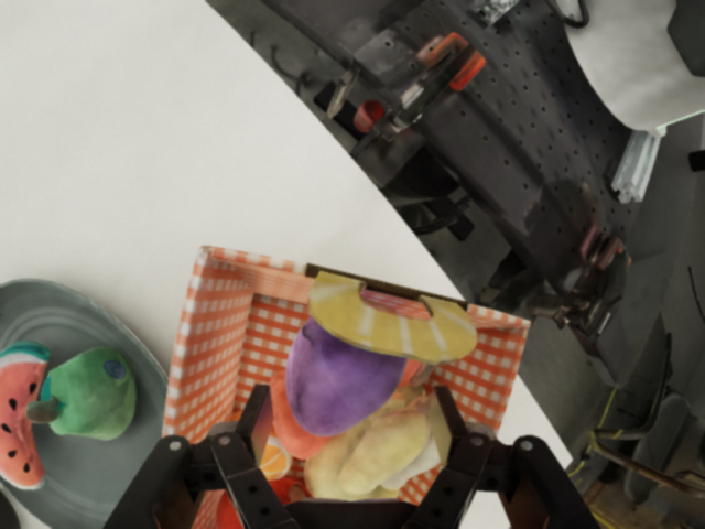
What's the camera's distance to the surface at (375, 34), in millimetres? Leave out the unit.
225
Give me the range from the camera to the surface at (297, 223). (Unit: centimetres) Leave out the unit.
24.4
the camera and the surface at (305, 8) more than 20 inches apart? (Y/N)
N
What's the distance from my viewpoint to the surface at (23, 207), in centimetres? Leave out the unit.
19.0
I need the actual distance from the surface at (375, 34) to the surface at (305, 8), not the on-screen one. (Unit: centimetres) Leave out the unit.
5.9
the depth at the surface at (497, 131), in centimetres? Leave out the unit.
23.6
